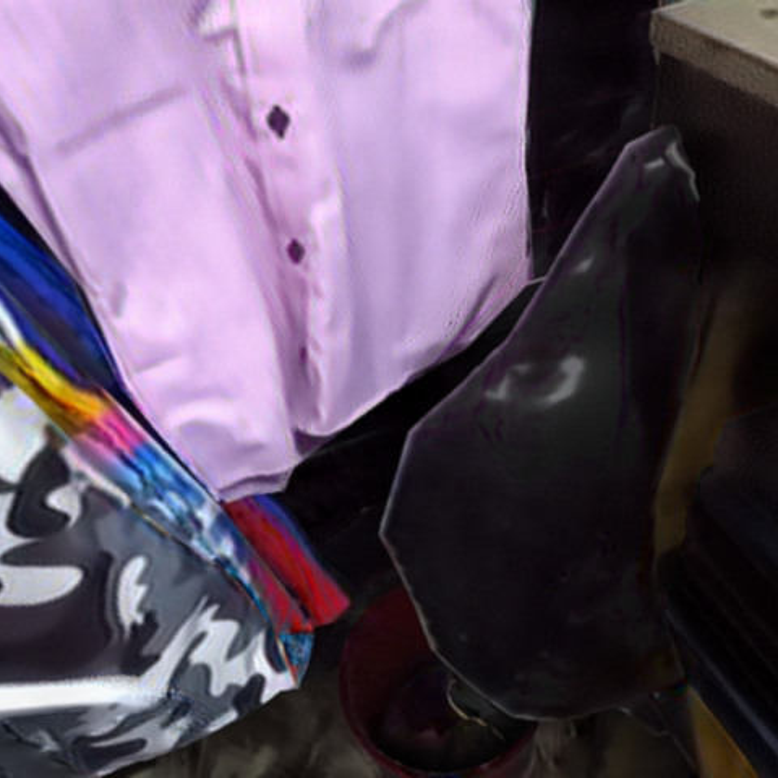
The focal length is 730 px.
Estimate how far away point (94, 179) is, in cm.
37.8
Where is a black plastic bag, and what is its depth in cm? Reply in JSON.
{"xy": [525, 613], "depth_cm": 50.3}
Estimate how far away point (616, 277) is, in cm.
38.8
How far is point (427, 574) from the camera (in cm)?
50.0
